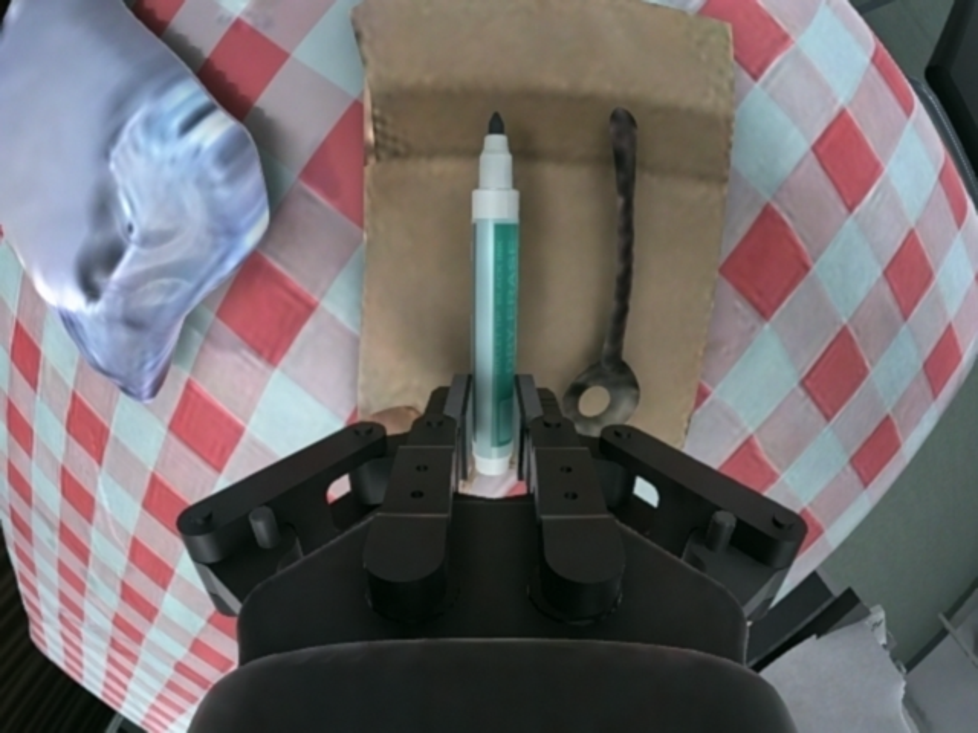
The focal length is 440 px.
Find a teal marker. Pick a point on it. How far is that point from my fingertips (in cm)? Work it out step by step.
Where the fingertips would meet: at (492, 406), depth ≈ 15.5 cm
Teal marker: at (489, 411), depth ≈ 15.2 cm
Ahead = object depth − fingertip depth = 15.2 − 15.5 = -0.3 cm
Right of the fingertips ≈ -0.1 cm
Down from the fingertips ≈ 0.1 cm
Total distance = √(ahead² + right² + down²) = √((-0.3)² + (-0.1)² + 0.1²) = 0.3 cm
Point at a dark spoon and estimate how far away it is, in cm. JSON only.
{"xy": [619, 390], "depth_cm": 18.1}
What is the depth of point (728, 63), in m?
0.128
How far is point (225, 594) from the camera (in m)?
0.067
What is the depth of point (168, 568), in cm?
24.2
